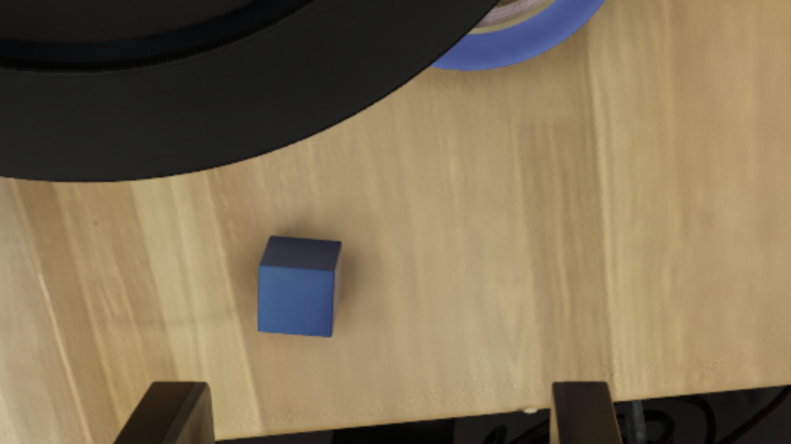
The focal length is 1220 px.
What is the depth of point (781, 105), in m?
0.412
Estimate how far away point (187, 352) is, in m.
0.452
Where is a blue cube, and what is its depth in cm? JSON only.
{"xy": [286, 267], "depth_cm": 40.9}
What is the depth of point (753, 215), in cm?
43.0
